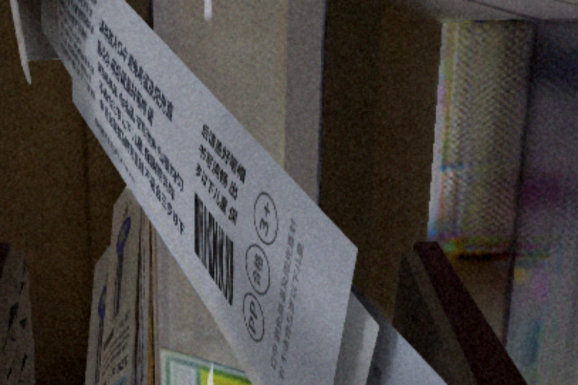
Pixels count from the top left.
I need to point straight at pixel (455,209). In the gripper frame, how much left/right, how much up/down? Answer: 3.3 inches right and 2.2 inches down.
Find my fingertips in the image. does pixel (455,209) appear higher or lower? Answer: Higher.
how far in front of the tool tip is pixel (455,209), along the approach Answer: 5.6 inches.
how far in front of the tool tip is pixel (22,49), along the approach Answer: 4.8 inches.
